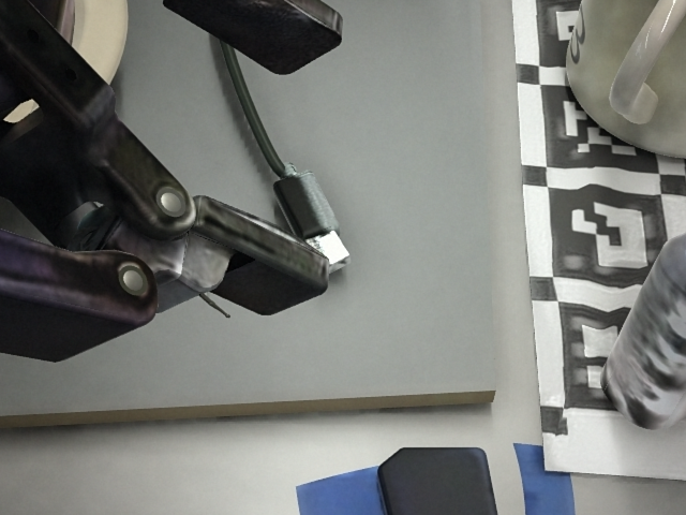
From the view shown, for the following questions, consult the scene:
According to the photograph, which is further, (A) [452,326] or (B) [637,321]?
(A) [452,326]

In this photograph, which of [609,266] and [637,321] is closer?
[637,321]

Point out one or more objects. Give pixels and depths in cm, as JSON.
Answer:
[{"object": "black cable", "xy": [310, 218], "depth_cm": 40.9}]

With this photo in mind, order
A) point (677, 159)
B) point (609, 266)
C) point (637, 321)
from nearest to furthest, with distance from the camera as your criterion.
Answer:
1. point (637, 321)
2. point (609, 266)
3. point (677, 159)

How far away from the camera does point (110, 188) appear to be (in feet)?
0.771

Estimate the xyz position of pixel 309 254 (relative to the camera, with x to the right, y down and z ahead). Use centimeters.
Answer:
(-0.7, -0.1, 26.8)

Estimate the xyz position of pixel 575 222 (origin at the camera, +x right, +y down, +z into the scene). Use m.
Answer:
(0.078, -0.012, 0.440)

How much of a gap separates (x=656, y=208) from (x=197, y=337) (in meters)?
0.165

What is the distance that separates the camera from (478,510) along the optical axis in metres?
0.368

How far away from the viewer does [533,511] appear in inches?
14.88

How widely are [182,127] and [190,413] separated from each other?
110mm

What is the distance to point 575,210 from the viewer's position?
17.43 inches

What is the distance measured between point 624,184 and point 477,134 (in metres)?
0.053

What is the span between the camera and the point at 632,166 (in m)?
0.456

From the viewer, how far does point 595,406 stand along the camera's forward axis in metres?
0.398

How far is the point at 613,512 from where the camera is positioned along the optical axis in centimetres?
38.0

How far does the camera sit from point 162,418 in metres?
0.383

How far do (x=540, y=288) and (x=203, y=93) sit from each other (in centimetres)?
13.5
